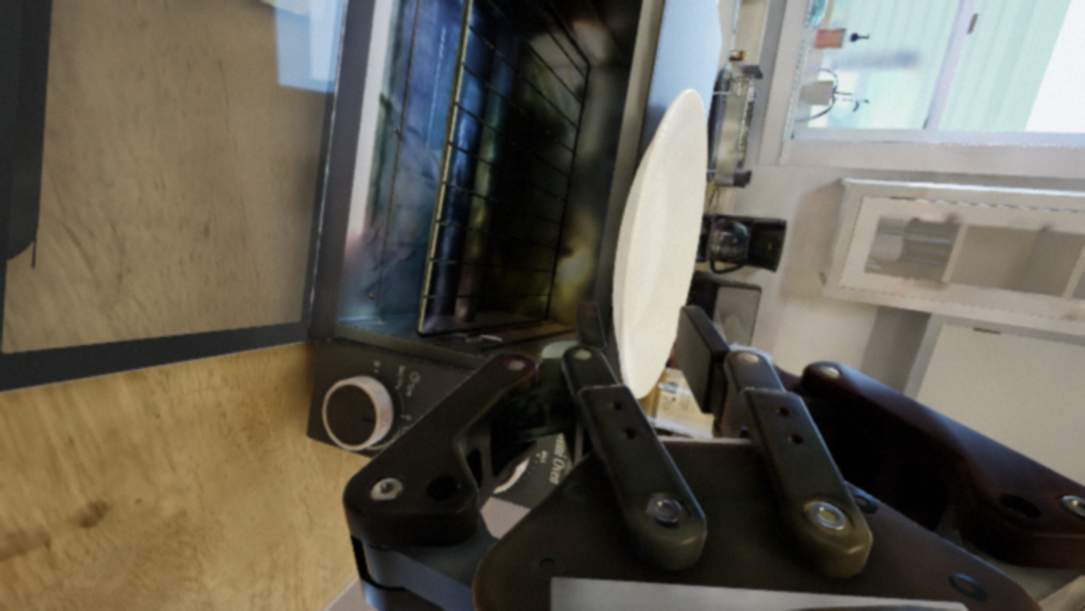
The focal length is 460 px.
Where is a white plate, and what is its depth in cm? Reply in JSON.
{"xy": [646, 306], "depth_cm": 30.1}
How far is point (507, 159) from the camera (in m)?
0.448
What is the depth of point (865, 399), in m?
0.107
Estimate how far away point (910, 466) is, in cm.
10.3
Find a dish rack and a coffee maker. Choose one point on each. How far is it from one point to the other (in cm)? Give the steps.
Dish rack: pixel (721, 173), depth ≈ 157.7 cm
Coffee maker: pixel (729, 242), depth ≈ 167.8 cm
Offset in the image plane ≈ 23.6 cm
Depth offset = 167.8 - 157.7 = 10.1 cm
Straight-line distance = sqrt(offset in the image plane^2 + depth offset^2) = sqrt(23.6^2 + 10.1^2) = 25.7 cm
